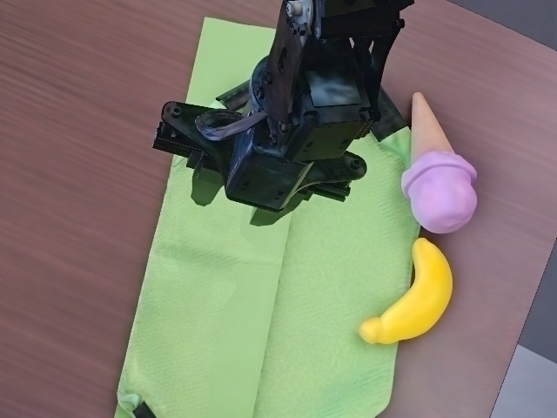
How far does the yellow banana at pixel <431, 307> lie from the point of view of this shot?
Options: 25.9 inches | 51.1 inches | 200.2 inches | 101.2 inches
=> 25.9 inches
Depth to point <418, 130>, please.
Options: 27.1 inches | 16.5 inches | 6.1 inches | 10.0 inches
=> 27.1 inches
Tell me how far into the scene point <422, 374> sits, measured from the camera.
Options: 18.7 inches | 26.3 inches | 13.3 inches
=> 26.3 inches
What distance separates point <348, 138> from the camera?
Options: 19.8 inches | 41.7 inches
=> 19.8 inches
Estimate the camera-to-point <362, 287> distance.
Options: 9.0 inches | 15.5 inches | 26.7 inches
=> 26.7 inches
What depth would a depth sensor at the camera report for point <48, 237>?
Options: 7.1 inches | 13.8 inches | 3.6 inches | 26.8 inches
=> 26.8 inches
